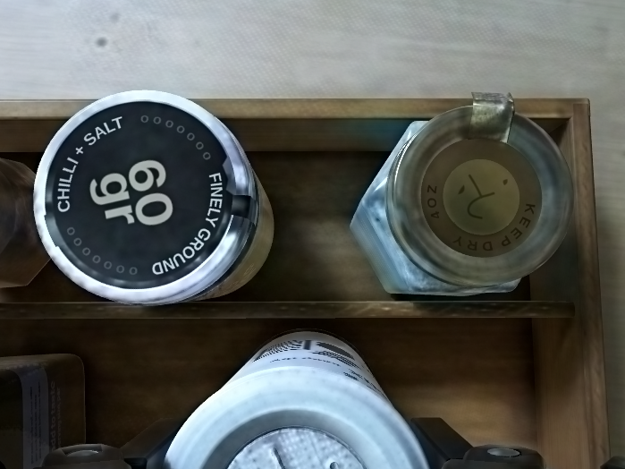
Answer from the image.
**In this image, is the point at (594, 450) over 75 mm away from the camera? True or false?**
True

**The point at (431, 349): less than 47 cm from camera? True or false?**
True

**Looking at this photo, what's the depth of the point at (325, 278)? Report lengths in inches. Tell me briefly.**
The point at (325, 278) sits 9.1 in from the camera.

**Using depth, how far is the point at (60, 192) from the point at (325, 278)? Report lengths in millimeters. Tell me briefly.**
Straight-line distance, the point at (60, 192) to the point at (325, 278): 111 mm.

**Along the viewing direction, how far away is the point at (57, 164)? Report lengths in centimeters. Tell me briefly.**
The point at (57, 164) is at a depth of 14.8 cm.

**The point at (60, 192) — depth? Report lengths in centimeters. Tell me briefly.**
The point at (60, 192) appears at a camera distance of 14.7 cm.

